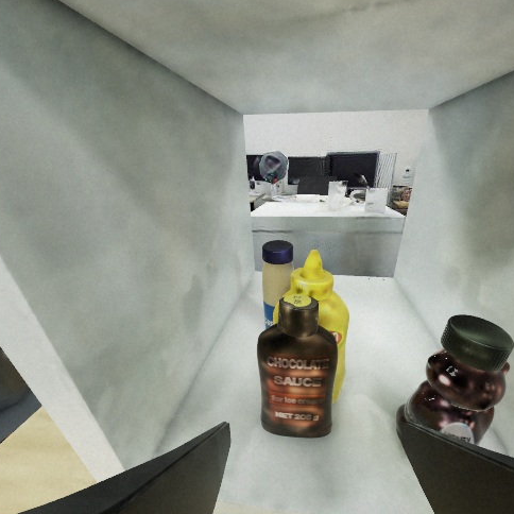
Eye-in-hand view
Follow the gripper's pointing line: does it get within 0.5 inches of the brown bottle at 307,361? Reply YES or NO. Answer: NO.
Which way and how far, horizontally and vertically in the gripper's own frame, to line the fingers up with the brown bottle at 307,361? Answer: 0.1 inches to the right / 1.2 inches down.
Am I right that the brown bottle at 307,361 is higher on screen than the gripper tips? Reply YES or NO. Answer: YES.
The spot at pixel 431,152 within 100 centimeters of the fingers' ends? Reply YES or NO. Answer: YES.
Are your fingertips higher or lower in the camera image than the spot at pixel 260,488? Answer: Higher.
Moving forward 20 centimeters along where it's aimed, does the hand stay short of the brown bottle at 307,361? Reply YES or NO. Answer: NO.
